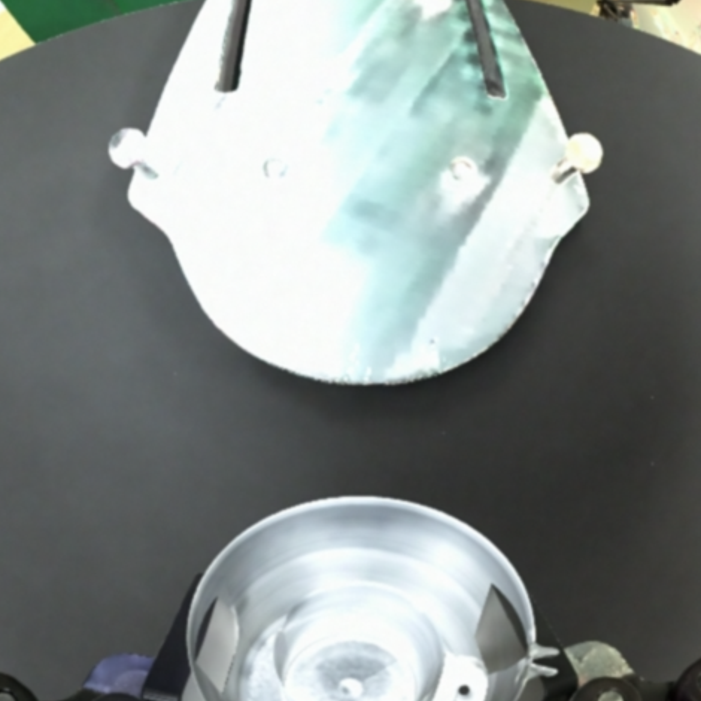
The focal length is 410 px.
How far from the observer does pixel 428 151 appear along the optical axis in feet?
0.454

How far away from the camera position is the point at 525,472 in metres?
0.161

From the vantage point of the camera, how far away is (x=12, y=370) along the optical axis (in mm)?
158

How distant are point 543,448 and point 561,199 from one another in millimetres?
103

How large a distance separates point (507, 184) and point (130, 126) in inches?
6.90

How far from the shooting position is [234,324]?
13.6cm

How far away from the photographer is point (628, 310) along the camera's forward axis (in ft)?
0.533

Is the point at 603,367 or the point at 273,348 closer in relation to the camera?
the point at 273,348

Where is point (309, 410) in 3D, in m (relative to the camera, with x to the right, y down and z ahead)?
(-0.016, 0.024, 0.160)

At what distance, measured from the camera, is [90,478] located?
15.8 cm

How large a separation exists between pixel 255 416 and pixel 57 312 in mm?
108

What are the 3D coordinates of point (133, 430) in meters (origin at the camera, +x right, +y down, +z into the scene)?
(-0.093, 0.036, 0.159)

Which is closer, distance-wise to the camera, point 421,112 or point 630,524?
point 421,112

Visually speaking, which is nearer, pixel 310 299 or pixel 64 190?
pixel 310 299

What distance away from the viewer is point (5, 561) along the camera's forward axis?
15.7 cm

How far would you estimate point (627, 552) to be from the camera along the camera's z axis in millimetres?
162

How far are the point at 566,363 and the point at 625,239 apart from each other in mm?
70
